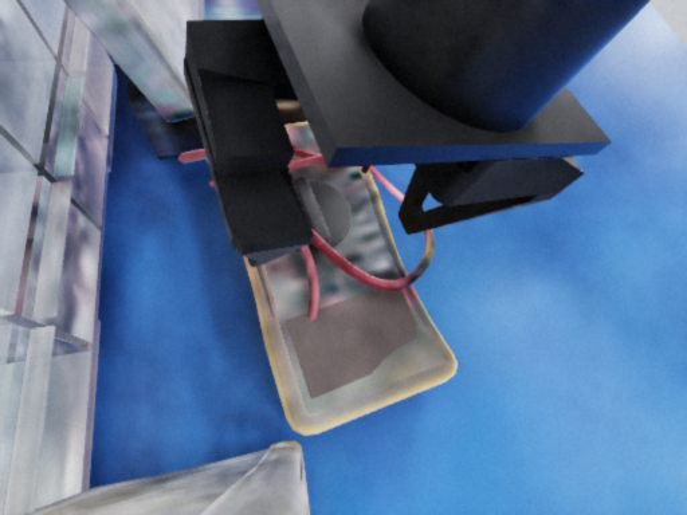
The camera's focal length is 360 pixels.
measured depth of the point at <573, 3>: 65mm.
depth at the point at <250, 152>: 89mm.
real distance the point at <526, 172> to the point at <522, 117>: 36mm.
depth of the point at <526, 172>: 121mm.
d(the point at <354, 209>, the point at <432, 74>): 117mm.
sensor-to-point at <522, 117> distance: 90mm.
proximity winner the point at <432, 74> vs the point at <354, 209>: The point at <432, 74>.
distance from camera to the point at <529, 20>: 68mm.
